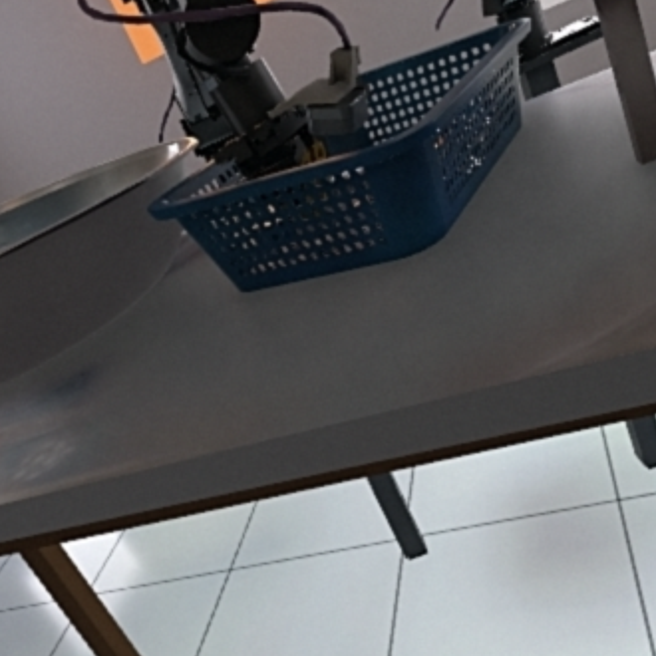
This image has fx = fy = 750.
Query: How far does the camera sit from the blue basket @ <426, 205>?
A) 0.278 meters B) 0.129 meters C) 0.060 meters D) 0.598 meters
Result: D) 0.598 meters
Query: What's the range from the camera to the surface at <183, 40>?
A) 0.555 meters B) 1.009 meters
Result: A) 0.555 meters
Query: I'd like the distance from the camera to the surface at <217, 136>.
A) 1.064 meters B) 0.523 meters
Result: A) 1.064 meters
